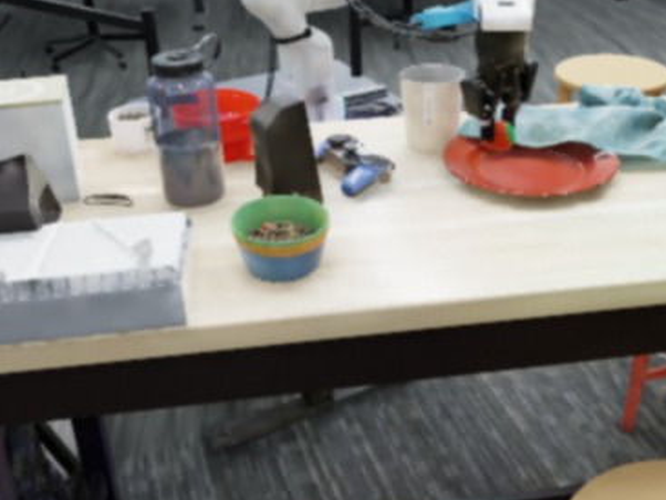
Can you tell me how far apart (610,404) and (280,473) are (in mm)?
877

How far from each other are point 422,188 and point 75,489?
1095 millimetres

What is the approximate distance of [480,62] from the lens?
1.206 meters

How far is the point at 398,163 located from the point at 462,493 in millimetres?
1029

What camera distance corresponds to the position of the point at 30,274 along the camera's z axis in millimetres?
953

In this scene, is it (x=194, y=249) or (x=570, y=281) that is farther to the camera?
(x=194, y=249)

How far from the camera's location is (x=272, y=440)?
7.502 ft

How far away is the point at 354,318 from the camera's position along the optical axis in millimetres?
1021

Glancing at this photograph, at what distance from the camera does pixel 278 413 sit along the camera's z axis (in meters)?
2.338

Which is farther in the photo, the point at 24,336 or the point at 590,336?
the point at 590,336

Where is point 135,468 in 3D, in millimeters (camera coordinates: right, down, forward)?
(-485, 538, 2237)

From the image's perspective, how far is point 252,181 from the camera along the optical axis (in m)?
1.326

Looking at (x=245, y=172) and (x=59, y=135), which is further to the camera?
(x=245, y=172)

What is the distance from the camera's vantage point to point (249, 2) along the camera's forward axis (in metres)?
1.717

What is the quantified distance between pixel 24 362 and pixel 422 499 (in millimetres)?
1292

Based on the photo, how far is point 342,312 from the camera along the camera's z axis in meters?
1.016

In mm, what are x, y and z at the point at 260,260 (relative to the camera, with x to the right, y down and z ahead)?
(-85, 12, 1053)
